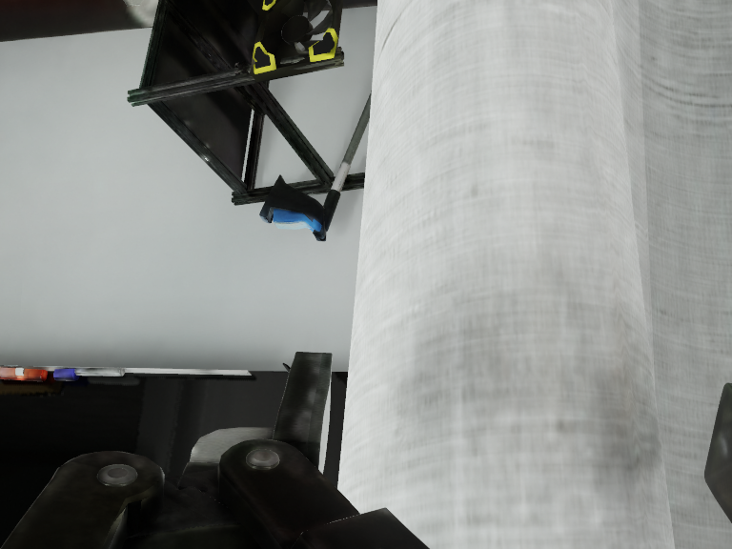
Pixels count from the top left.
Looking through the camera, the red marker @ (19, 372) is about 59.5 inches away.
Comparing the surface at (563, 448) and the surface at (149, 72), the more distant object is the surface at (149, 72).
The surface at (670, 468) appears at a camera distance of 9.2 inches.
The camera's distance to the surface at (123, 124) is greater than its distance to the surface at (83, 506) by 67.9 inches.
